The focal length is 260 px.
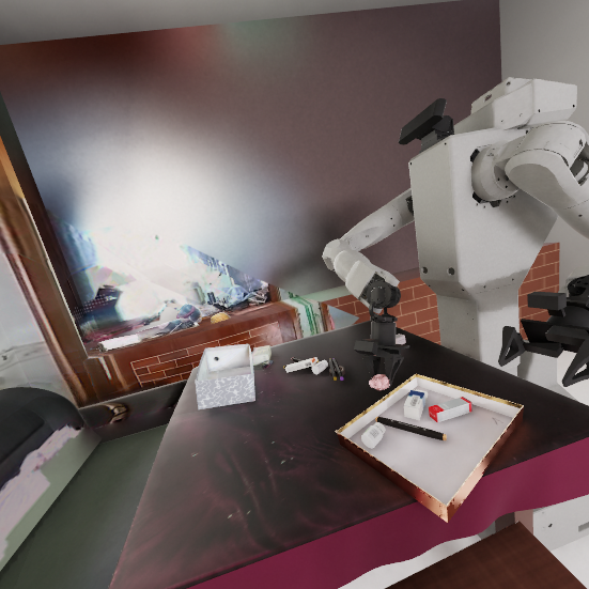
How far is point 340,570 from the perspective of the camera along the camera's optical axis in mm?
437

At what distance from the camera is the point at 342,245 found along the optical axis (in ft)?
3.137

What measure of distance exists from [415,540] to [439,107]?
1.020 m

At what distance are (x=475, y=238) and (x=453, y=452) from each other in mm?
614

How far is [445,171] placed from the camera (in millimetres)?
795

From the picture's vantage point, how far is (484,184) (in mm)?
763

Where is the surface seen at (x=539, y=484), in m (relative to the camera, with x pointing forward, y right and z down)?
(0.511, 0.484, 0.382)

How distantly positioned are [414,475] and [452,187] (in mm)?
753

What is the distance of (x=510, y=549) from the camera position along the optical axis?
0.570 m

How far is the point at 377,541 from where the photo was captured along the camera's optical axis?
0.445 meters

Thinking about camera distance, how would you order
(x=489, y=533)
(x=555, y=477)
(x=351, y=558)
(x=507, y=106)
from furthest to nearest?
(x=489, y=533)
(x=507, y=106)
(x=555, y=477)
(x=351, y=558)

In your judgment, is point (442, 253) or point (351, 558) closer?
point (351, 558)

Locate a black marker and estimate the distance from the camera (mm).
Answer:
(428, 433), 557 mm

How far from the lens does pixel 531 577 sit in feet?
1.707

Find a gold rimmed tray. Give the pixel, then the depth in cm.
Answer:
(403, 459), 51.9 cm

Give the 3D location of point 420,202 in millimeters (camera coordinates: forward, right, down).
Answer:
(915, 427, -306)

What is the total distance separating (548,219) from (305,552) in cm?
112.4

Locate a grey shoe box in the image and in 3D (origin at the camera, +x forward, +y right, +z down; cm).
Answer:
(237, 380), at (80.9, -18.7, 28.4)

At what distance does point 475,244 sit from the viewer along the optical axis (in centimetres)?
81.8

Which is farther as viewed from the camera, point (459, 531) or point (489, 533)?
point (489, 533)
